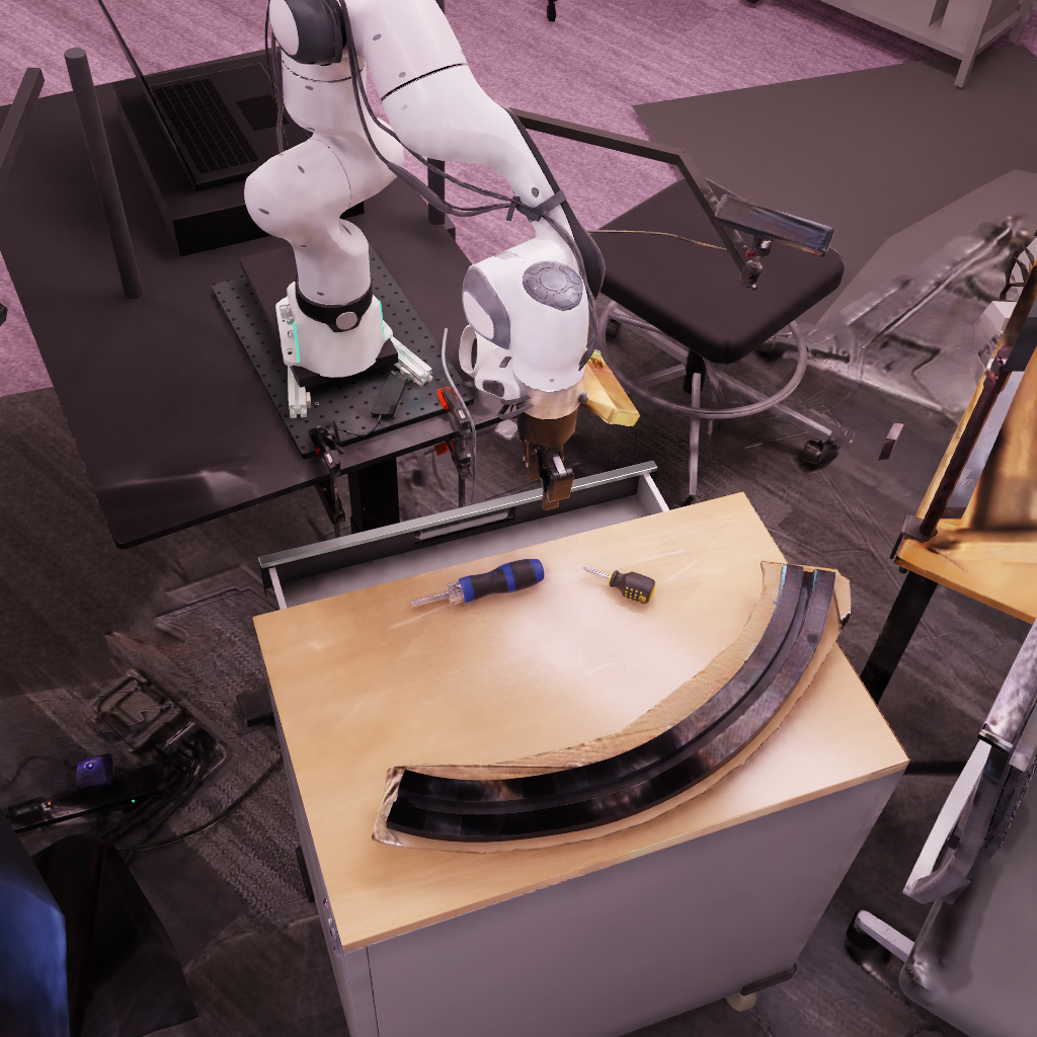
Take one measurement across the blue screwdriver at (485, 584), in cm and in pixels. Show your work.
True span ≈ 18.1 cm
Edge pixels: (411, 607), (543, 567)
Span in the image = √((543 − 411)² + (607 − 567)²) = 138 px
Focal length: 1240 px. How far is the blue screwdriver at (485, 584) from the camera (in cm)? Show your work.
Depth = focal length × true span ÷ span in the image = 1240 × 18.1 ÷ 138 = 162.6 cm
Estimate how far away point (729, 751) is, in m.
1.42
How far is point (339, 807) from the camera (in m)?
1.43
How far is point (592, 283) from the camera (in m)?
1.50
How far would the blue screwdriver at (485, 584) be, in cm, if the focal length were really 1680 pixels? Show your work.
Depth = focal length × true span ÷ span in the image = 1680 × 18.1 ÷ 138 = 220.3 cm
